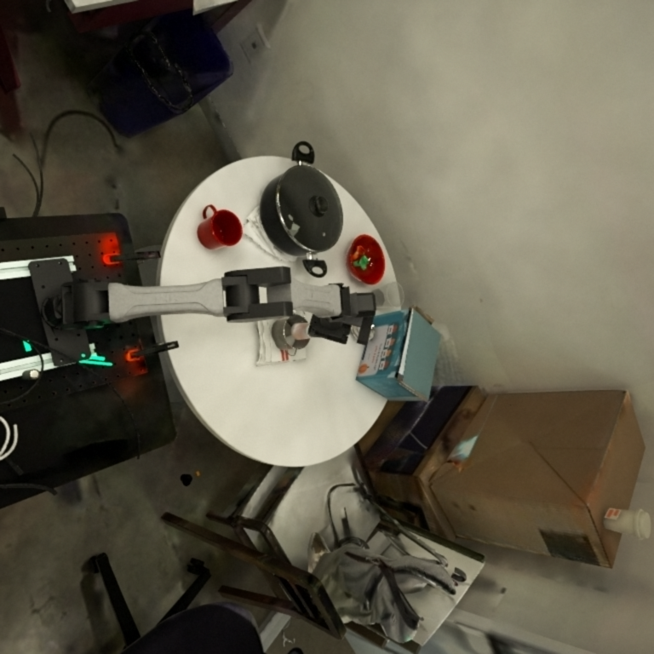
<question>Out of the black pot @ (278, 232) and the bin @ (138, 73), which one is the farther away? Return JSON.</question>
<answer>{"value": "bin"}</answer>
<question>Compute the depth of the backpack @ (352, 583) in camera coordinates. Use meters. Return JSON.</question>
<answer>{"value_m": 1.54}</answer>
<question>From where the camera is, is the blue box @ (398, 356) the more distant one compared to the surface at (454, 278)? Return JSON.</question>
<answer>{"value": false}</answer>
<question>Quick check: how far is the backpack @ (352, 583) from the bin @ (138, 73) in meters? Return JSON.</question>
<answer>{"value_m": 1.72}</answer>
